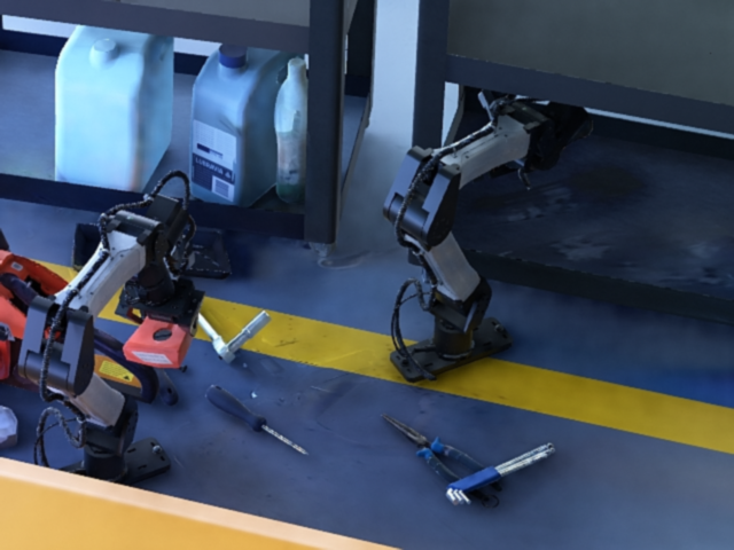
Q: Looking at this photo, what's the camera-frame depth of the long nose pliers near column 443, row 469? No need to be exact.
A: Approx. 4.3 m
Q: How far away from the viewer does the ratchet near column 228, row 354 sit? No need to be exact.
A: Approx. 4.4 m
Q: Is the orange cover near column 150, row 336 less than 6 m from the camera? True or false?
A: True
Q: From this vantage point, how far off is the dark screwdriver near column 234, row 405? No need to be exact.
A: Approx. 4.4 m
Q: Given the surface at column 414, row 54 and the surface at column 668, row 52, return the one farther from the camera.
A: The surface at column 414, row 54
